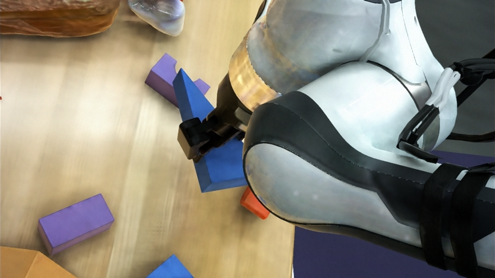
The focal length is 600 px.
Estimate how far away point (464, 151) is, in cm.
242.2
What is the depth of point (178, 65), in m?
0.850
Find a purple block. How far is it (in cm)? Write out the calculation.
Pixel: (56, 233)
Endpoints: (42, 238), (108, 208)
Size in pixels = √((108 - 42)² + (238 - 208)²) = 72 px
True size ≈ 7.9 cm
Depth = focal length × true size / size in pixels = 600 × 7.9 / 72 = 65.8 cm
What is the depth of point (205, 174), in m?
0.689
